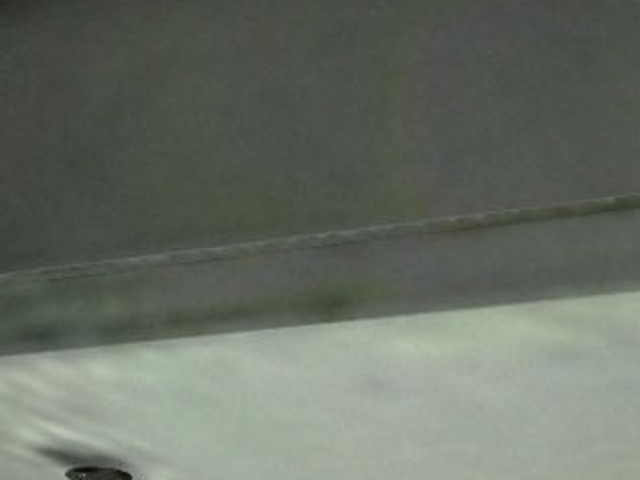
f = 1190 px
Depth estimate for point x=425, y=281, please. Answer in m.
The camera is 0.256 meters from point x=425, y=281.

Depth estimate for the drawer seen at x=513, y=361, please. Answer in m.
The camera is 0.276 meters from the drawer seen at x=513, y=361.

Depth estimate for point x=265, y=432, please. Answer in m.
The camera is 0.325 meters from point x=265, y=432.

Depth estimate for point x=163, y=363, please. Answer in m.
The camera is 0.279 meters from point x=163, y=363.

